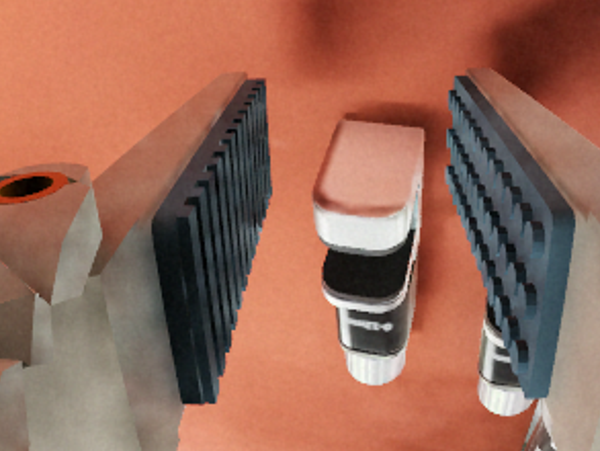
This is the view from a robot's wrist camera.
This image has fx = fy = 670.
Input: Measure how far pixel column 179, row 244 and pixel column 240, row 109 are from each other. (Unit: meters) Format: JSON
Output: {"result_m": 0.034}
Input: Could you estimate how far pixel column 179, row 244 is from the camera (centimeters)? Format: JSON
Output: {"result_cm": 5.4}
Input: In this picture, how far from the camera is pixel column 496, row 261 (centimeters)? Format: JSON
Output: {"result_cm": 7.2}
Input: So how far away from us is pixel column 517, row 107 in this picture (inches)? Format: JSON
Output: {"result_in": 3.0}
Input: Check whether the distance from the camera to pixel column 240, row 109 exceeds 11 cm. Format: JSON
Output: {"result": false}
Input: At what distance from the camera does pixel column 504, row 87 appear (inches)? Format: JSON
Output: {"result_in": 3.4}
